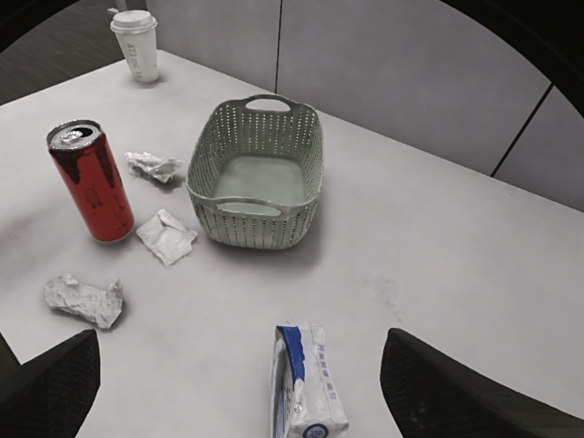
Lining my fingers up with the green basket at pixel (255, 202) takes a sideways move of 0.010 m right.
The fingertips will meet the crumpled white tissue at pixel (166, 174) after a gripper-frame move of 0.115 m left, 0.033 m up and 0.382 m forward.
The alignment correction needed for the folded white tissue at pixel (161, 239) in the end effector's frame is 0.103 m left and 0.040 m down.
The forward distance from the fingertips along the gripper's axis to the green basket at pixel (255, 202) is 0.225 m.
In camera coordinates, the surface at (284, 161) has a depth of 0.542 m.
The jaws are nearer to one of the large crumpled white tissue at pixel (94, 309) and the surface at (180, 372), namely the surface at (180, 372).
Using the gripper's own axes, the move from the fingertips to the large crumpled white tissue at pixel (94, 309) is 0.153 m left, 0.092 m down and 0.223 m forward.
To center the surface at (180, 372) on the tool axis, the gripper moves 0.060 m left and 0.136 m down.
